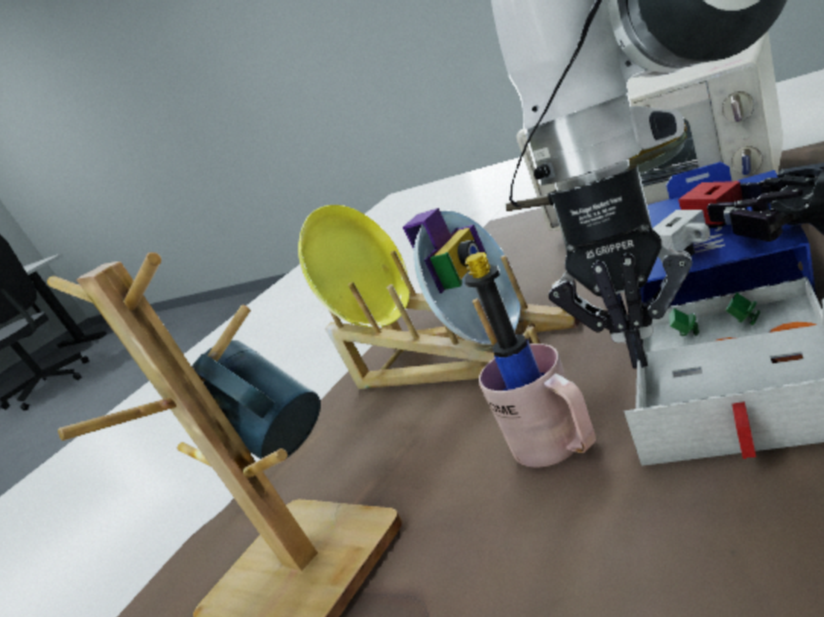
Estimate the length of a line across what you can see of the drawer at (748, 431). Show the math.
Real size ~ 5.3 cm
Edges: (745, 390), (750, 457)
Size in the image = sqrt((750 - 745)**2 + (457 - 390)**2) = 67 px
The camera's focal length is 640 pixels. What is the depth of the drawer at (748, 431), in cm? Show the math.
Distance = focal length * real size / size in the image = 640 * 5.3 / 67 = 50.6 cm
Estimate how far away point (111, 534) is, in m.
0.847
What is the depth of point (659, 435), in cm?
55.9
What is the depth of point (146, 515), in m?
0.854
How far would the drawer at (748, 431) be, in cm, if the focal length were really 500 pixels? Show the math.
Distance = focal length * real size / size in the image = 500 * 5.3 / 67 = 39.6 cm
